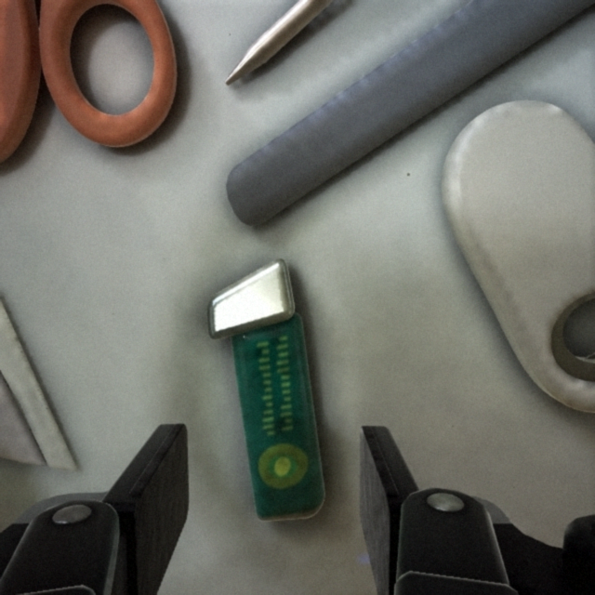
Prompt: Along the viewing direction, how far away is the long flat strip near (x=10, y=350)?
Response: Somewhere near 175 mm.

Prompt: what is distance of the green lighter near (x=271, y=390) to the camera
Response: The camera is 167 mm from the green lighter near (x=271, y=390).

Prompt: Can you tell how far the grey spatula near (x=503, y=36) is from the camera?
Response: It's 160 mm away.

Prompt: does the point at (x=12, y=451) exceed 400 mm in distance from the camera
Write 1 for yes and 0 for no.
Response: 0

Prompt: Please report the distance between the lens and the point at (x=147, y=405).
Response: It's roughly 181 mm from the lens.

